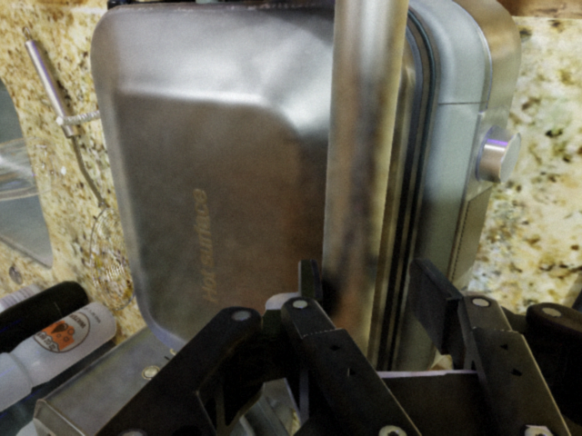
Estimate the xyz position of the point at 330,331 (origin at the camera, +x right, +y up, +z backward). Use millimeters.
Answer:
(10, -29, -100)

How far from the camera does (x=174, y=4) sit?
0.226 m

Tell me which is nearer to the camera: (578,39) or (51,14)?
(578,39)

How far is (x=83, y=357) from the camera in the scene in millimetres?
661

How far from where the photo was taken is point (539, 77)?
25.3 cm

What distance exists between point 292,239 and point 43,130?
0.556 metres

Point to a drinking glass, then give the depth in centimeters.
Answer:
(2, 179), 51.8 centimeters

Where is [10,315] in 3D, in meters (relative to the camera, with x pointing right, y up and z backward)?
(-0.449, -0.156, -0.632)

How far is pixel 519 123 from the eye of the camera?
0.268 m

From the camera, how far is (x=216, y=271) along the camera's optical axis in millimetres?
256

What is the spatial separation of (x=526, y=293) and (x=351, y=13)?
28.3 cm

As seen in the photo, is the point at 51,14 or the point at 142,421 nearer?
the point at 142,421

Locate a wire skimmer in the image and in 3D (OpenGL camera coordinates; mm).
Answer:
(61, 104), at (-304, 151, -523)

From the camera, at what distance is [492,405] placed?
7.8cm

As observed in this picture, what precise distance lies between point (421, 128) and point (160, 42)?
6.07 inches

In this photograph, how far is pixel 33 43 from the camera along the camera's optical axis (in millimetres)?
511

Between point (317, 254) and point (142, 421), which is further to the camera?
point (317, 254)

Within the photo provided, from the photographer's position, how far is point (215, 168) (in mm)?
223

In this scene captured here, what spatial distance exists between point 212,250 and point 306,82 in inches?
4.71
